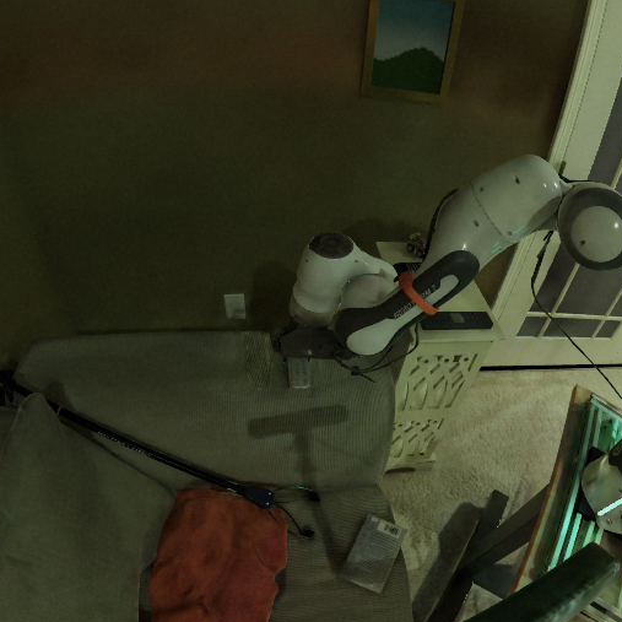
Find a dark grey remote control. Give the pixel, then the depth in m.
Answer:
(443, 320), 0.978 m

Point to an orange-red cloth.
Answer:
(226, 557)

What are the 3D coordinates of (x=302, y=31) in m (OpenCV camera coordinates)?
(-0.023, -0.732, 0.916)

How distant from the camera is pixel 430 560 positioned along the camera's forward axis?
1200 millimetres

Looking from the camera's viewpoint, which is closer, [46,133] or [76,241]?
[46,133]

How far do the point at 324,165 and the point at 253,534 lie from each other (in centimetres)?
100.8

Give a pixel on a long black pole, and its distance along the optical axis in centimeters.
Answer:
(248, 493), 87.2 centimeters

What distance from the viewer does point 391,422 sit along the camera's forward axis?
0.959 metres

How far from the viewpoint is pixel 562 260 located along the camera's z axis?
4.763ft

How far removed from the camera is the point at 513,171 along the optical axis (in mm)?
488

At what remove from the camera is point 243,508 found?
2.882ft

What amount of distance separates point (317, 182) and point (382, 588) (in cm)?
111.0

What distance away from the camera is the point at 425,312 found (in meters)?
0.589

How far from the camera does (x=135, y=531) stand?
74.7 centimetres

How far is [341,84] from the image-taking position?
1.021 m

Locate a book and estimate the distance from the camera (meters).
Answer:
(378, 560), 0.824 meters

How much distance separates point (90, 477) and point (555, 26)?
64.57 inches

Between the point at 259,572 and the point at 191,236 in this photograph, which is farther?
the point at 191,236

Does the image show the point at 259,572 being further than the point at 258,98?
No

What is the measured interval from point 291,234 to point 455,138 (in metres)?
0.603

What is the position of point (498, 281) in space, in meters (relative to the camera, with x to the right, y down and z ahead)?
(0.729, -0.132, 1.510)
